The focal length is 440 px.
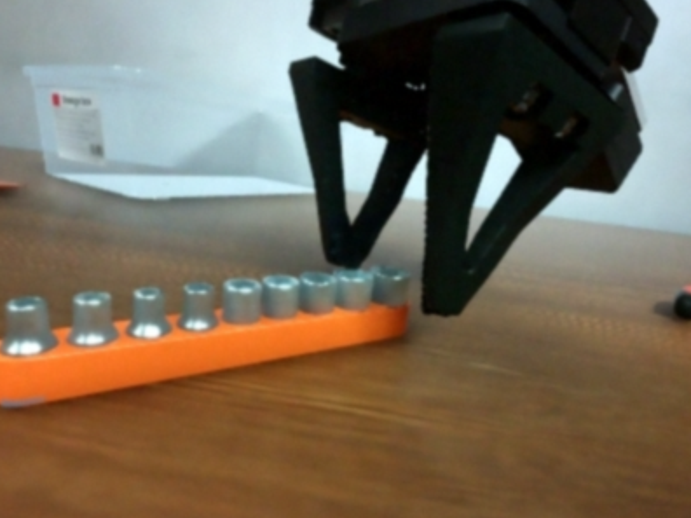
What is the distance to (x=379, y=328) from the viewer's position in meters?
0.154

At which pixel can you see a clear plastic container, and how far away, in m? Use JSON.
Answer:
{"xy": [105, 145], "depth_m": 0.378}

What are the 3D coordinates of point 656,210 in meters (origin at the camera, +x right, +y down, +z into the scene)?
(0.458, -0.071, 0.635)

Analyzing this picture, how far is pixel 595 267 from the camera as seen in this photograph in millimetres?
322

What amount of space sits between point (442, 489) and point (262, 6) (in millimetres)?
699

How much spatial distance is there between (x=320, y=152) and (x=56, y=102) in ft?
1.178

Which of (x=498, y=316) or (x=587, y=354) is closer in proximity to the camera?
(x=587, y=354)

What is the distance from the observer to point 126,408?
0.104 metres

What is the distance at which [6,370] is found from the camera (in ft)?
0.320

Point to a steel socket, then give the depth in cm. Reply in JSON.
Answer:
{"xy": [34, 318], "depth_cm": 10.0}

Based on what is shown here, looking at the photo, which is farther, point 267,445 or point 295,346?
point 295,346

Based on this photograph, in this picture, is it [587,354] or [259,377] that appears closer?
[259,377]

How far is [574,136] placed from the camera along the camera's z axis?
5.07 inches

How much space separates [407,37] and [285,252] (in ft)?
0.520

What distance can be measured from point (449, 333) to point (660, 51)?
2.131 feet

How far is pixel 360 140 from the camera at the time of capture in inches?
26.21

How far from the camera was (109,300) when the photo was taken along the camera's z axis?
4.30 inches

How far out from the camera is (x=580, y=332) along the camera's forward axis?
18.6 cm

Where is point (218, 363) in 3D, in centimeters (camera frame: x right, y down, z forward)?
(-3.5, 2.9, 12.4)
